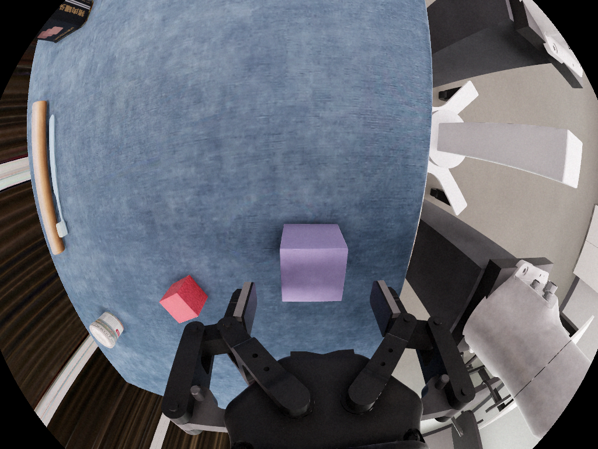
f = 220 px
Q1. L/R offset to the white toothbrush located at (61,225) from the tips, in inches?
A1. Looks like 14.1 inches left.

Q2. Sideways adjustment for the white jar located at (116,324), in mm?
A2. Around 318 millimeters left.

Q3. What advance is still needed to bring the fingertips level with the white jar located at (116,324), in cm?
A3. 4.7 centimeters more.

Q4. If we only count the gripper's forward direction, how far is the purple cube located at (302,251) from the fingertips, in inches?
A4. Approx. 0.4 inches.

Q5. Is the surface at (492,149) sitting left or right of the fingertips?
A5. right

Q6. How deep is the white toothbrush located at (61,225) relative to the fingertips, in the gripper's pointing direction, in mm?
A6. That'd be 47 millimeters.

